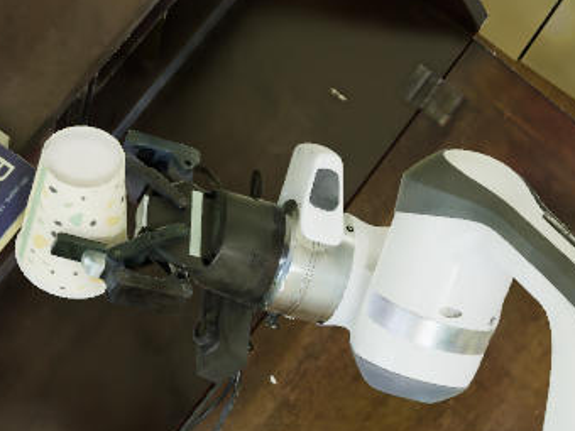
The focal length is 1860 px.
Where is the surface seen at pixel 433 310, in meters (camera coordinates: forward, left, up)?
(1.318, -0.103, -0.067)

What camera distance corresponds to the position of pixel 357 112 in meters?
1.891

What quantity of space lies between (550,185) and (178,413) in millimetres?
465

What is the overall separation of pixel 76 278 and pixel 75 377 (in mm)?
391

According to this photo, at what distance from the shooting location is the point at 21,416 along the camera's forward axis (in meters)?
1.728

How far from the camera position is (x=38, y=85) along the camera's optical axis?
156.6 centimetres

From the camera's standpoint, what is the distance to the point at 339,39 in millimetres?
1914

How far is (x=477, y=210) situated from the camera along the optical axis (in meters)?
1.291

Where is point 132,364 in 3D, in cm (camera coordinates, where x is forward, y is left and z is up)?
(176.3, 14.7, -14.1)

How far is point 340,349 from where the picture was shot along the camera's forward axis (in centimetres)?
181.6

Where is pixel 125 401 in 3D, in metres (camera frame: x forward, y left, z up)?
(1.750, 0.152, -0.175)

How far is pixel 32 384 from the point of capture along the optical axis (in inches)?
68.49

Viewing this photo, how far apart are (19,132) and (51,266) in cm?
21.3

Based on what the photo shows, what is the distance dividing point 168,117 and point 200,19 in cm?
11.2

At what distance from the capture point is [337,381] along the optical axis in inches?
71.13

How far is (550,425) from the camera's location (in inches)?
46.75

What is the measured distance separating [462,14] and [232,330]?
0.619 meters

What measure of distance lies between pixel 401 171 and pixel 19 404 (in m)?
0.453
